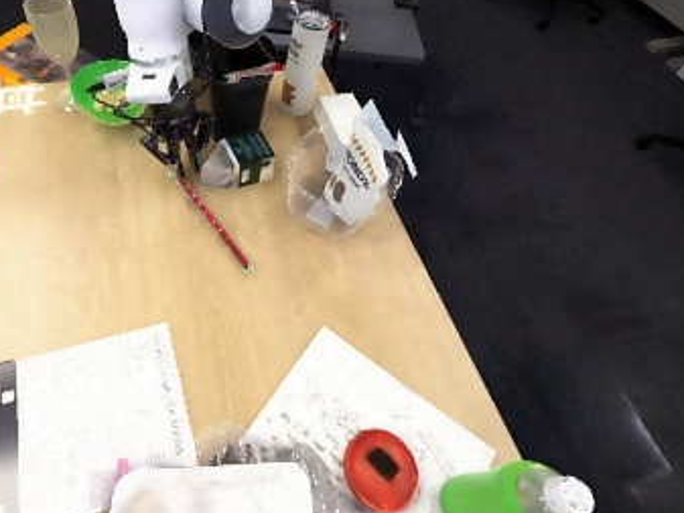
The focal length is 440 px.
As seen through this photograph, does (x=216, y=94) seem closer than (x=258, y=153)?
Yes

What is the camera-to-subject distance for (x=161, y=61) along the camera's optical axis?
1.839 ft

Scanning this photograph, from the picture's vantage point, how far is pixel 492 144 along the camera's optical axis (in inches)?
88.24

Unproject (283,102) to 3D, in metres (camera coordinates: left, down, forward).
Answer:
(0.138, -0.329, 0.918)

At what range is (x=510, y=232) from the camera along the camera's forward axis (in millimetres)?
1971

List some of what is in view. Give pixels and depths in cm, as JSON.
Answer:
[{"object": "printed sheet", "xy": [88, 412], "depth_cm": 53.7}, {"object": "white paper sheet", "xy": [337, 390], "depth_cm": 65.7}]

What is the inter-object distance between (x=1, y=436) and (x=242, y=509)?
0.327m

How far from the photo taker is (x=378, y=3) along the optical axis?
3.929ft

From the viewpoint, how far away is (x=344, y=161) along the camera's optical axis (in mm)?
777

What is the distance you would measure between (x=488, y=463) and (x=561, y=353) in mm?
1173

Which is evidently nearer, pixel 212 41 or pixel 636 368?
pixel 212 41

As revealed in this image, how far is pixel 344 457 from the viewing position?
0.609m

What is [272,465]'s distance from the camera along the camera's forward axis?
531mm

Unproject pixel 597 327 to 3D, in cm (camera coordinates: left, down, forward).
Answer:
(-83.8, 23.7, 182.8)

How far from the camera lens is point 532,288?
72.64 inches

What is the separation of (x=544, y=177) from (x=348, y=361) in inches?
71.24

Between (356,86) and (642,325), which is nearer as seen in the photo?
(642,325)

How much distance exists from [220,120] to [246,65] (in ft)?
0.482
